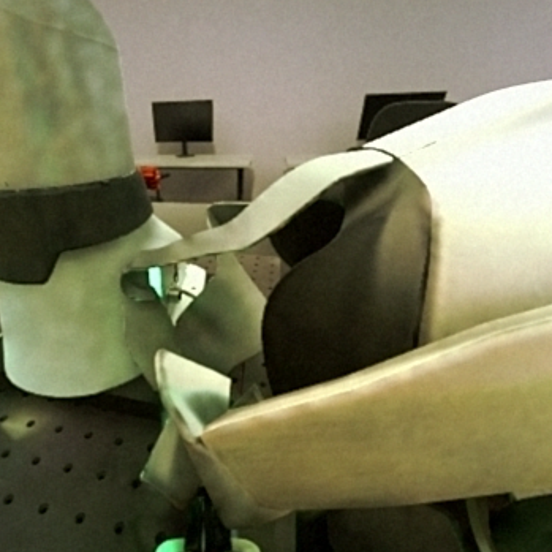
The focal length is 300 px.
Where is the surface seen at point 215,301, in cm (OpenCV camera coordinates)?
(-5.1, 2.0, 20.7)

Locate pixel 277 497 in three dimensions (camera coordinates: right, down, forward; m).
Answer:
(-0.003, 0.056, 0.075)

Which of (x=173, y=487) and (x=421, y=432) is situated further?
(x=173, y=487)

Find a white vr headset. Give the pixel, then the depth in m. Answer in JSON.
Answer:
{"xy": [538, 351], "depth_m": 0.064}

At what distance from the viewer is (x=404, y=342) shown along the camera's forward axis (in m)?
0.083

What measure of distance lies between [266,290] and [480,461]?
0.363 meters

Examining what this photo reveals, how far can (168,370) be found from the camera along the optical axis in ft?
0.344

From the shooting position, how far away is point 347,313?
0.286 feet

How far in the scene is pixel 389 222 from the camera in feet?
0.316

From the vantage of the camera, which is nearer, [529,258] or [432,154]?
[529,258]

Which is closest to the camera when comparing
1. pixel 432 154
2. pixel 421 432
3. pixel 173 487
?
pixel 421 432

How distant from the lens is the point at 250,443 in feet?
0.225

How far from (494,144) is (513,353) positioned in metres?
0.067

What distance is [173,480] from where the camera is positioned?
13.7 centimetres

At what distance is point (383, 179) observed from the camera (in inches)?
5.02

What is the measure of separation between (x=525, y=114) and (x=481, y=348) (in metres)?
0.086

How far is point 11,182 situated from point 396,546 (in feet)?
0.971

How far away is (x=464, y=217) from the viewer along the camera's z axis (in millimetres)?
88
